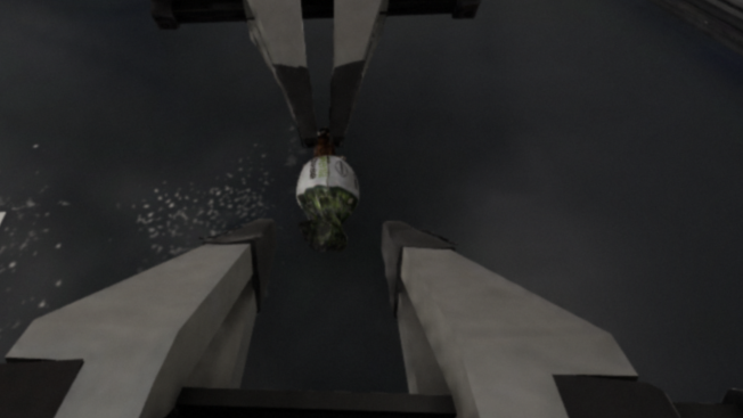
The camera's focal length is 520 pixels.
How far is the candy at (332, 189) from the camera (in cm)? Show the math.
Actual span ≈ 2.1 cm
Edges: (296, 189), (358, 189)
Span in pixels = 358 - 296 = 62 px
Distance from the camera = focal length × actual span / span in pixels = 520 × 2.1 / 62 = 17.6 cm
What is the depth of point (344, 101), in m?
0.195
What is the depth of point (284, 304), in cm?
18.4
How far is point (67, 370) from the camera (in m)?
0.074
